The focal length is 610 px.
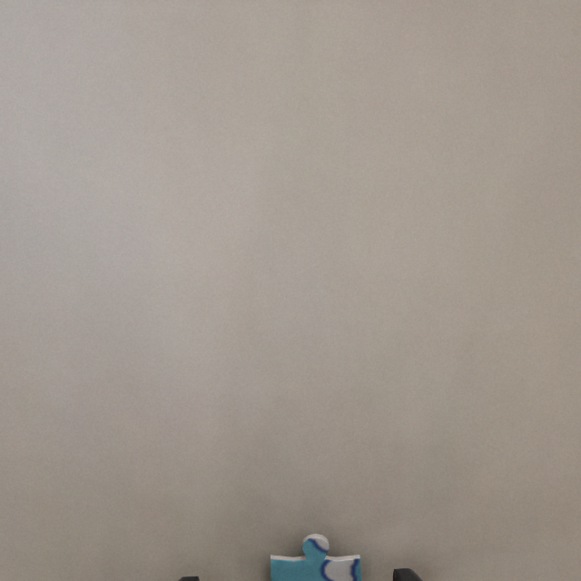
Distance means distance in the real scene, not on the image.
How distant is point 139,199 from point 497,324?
0.058m

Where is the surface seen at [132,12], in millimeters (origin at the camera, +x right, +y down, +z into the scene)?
(-21, -37, 82)

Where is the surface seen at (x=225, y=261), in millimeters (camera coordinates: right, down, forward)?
(-10, -4, 92)

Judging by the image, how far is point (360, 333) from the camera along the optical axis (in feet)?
0.313

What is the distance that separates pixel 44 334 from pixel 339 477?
53mm

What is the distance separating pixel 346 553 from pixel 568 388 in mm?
48

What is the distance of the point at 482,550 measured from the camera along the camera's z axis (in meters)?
0.108

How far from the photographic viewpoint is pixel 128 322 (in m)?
0.094

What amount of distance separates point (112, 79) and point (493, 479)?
0.287 feet

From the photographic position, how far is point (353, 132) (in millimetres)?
86

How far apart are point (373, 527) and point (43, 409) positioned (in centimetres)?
5.9

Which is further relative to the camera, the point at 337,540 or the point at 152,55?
the point at 337,540

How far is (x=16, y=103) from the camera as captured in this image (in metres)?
0.085

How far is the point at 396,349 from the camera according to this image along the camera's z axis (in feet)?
0.316

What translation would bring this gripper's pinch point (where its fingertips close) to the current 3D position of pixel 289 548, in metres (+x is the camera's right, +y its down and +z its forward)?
(-0.001, -0.007, 0.005)

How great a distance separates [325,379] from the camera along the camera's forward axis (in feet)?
0.321

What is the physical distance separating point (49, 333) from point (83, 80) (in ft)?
0.126

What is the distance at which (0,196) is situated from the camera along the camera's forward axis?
0.290 ft

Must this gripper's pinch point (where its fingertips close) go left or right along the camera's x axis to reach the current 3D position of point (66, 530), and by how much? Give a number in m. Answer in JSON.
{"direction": "left", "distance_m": 0.040}

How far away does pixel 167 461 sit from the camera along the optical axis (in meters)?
0.102

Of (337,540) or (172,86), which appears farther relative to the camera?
(337,540)

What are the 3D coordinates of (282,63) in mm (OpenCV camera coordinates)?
(-1, -31, 84)

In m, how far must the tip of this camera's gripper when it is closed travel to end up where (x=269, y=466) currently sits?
0.023
